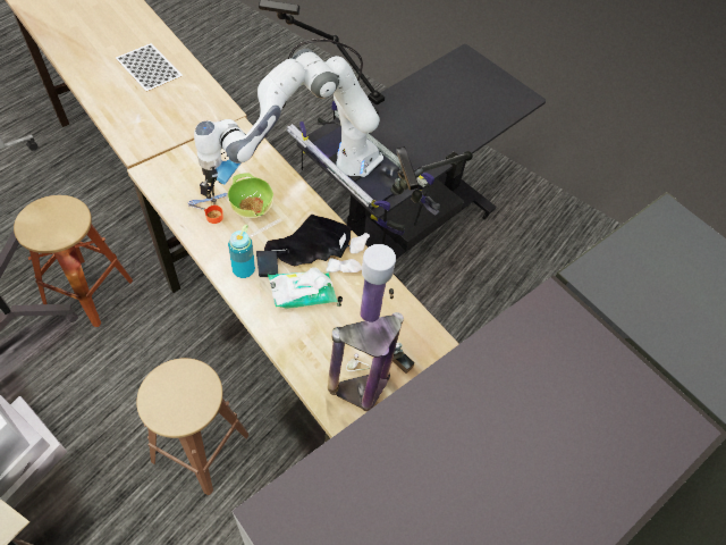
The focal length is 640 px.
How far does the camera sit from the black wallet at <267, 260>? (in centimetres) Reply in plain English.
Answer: Around 253 cm.
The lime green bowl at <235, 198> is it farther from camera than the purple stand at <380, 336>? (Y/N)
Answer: Y
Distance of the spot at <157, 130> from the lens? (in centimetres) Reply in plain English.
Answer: It's roughly 292 cm from the lens.
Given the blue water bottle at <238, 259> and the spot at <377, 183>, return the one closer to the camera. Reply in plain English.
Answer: It looks like the blue water bottle at <238, 259> is nearer.
